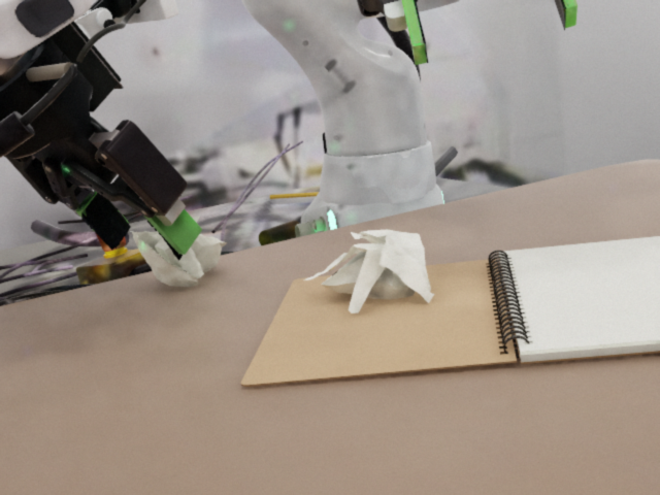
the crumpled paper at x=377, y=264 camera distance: 65.6 cm.
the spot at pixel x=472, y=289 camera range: 66.7 cm.
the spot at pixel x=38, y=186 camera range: 77.7 cm.
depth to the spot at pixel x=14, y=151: 68.3 cm.
